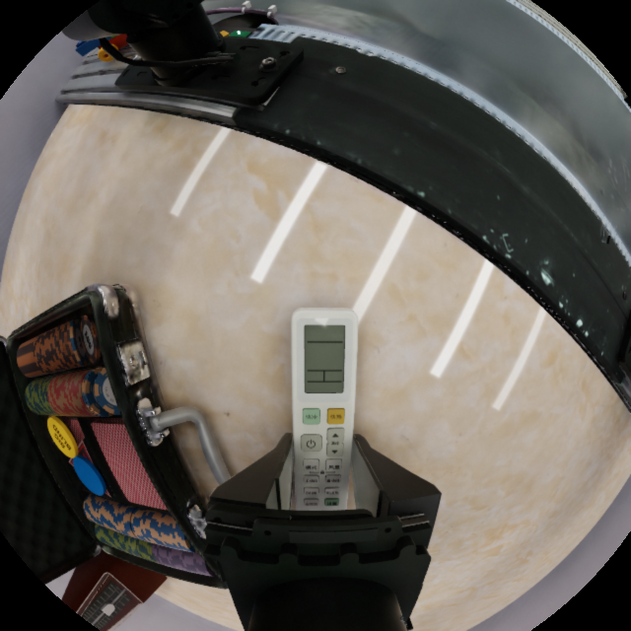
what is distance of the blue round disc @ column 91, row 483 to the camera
0.163m
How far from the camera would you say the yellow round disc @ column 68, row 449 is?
0.160m
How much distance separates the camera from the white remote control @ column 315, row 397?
0.140m
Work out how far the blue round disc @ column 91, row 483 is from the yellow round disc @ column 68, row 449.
0.043m
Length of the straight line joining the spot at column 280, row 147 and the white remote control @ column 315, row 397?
0.164m
